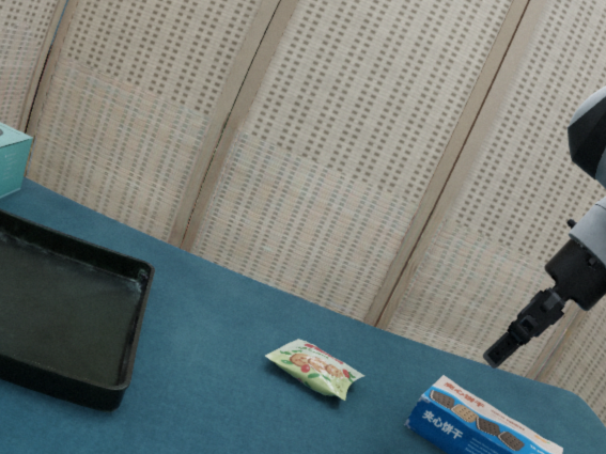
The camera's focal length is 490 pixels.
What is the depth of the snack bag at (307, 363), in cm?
64.5
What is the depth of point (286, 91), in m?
1.005
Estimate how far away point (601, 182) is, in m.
0.437
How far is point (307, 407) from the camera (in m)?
0.559
